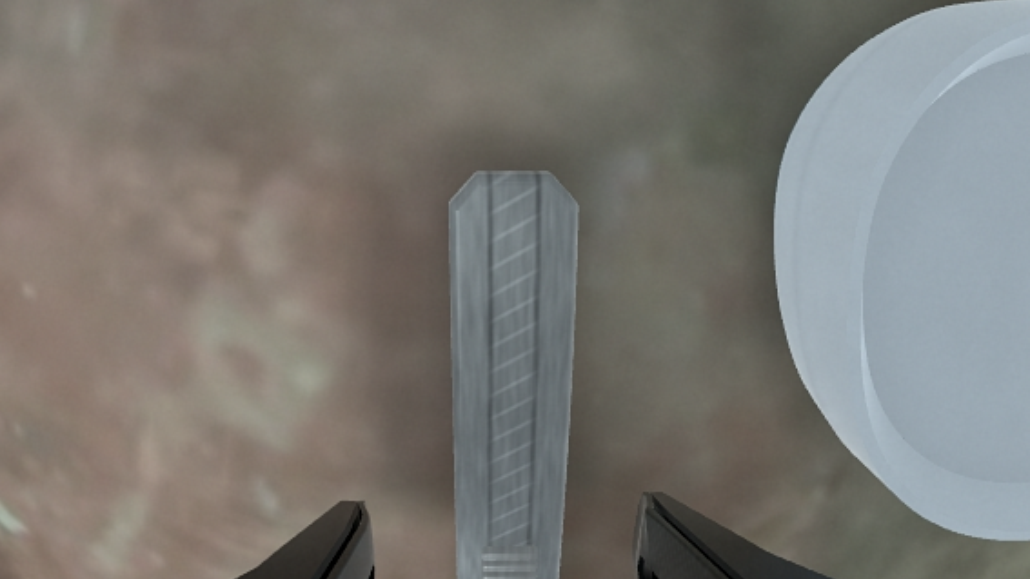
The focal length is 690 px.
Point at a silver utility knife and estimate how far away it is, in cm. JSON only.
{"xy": [522, 463], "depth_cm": 12.4}
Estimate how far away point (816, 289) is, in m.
0.095
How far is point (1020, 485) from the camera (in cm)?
10.2
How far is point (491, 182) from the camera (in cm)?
10.8
